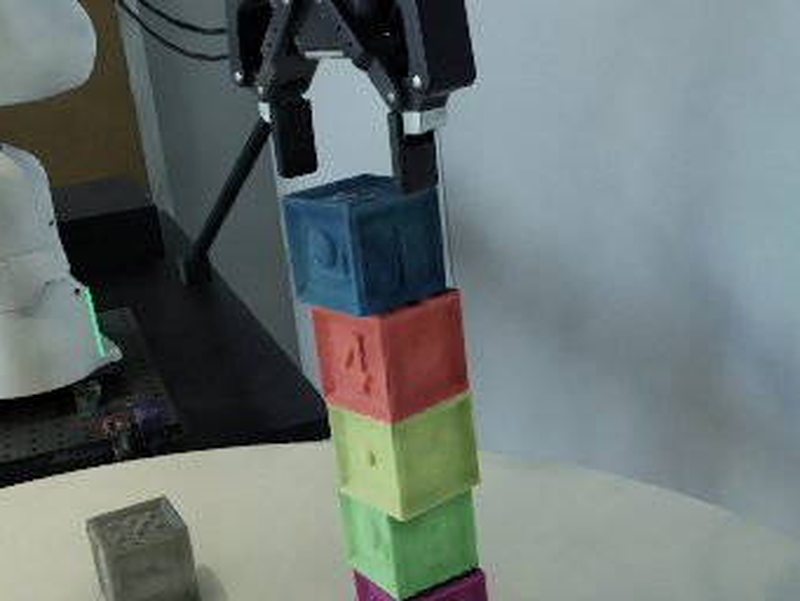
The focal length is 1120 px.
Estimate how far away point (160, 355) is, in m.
1.33
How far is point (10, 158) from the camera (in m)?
1.09
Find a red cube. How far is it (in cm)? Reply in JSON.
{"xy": [428, 360], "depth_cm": 54.5}
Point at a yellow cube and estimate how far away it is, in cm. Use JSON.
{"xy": [421, 477], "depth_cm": 56.1}
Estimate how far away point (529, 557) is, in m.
0.72
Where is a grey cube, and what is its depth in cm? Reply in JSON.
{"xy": [127, 555], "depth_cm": 69.1}
